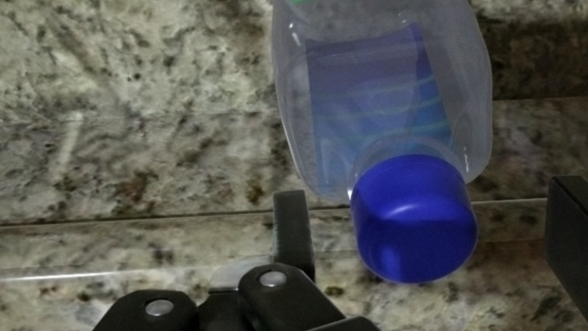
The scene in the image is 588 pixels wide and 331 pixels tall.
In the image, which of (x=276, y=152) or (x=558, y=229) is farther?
(x=276, y=152)

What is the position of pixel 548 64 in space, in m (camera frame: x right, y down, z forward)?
(0.127, -0.050, 0.361)

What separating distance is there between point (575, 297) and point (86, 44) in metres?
0.26

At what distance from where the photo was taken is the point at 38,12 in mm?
335

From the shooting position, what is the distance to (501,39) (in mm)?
351

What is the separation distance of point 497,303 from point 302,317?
20.5cm

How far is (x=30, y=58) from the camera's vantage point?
0.35m

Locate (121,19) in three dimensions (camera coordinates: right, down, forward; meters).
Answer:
(-0.079, -0.067, 0.339)

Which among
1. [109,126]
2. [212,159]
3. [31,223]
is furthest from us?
[109,126]

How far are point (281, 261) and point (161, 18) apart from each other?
0.23 m

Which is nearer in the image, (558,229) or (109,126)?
(558,229)

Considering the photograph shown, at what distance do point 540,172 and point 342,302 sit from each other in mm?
111

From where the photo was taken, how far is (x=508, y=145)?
13.54 inches

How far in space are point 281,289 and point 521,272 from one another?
0.19 m

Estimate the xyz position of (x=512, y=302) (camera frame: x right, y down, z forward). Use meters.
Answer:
(0.088, 0.055, 0.296)

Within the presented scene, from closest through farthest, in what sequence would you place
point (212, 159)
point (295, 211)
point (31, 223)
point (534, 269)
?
point (295, 211) < point (534, 269) < point (31, 223) < point (212, 159)

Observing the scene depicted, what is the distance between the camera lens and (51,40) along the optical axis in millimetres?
345

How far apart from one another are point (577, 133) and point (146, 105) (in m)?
0.21

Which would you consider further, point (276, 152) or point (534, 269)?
point (276, 152)

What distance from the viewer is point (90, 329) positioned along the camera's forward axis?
0.972 ft

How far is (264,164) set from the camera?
340 mm

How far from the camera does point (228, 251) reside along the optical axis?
0.28m

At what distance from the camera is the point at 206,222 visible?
0.973 ft
